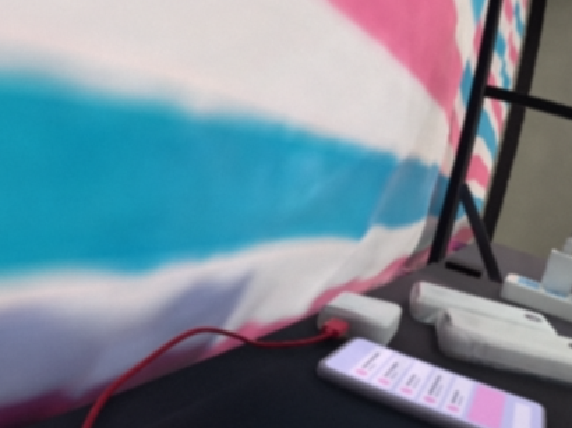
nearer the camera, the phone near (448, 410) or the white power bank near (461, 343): The phone
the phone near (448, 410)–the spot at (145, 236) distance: 18.5 cm
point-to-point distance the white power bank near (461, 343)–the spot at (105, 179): 28.6 cm
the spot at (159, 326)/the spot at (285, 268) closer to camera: The spot at (159, 326)
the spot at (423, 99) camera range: 34.9 cm
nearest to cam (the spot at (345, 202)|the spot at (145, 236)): The spot at (145, 236)
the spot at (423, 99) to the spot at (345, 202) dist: 10.4 cm
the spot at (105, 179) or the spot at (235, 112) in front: The spot at (105, 179)
